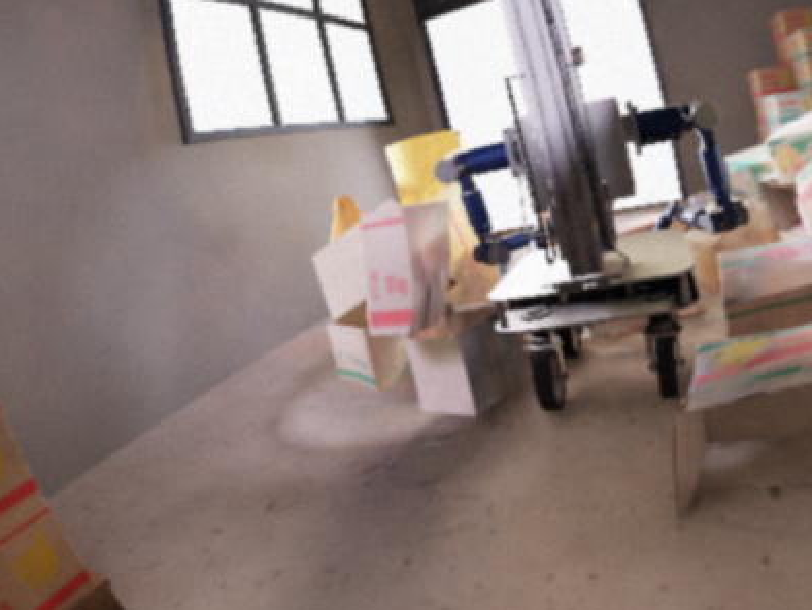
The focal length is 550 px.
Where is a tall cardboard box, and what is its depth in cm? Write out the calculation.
Pixel: (413, 240)
Opposite edges: (403, 206), (414, 332)
Apparent size = sqrt((414 - 403)^2 + (332 - 206)^2) = 126 px
Actual size: about 31.4 cm
Depth = focal length * actual size / apparent size = 550 * 31.4 / 126 = 137.1 cm
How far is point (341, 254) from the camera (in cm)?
179.9
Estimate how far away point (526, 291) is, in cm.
132.1
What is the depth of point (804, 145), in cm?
178.7
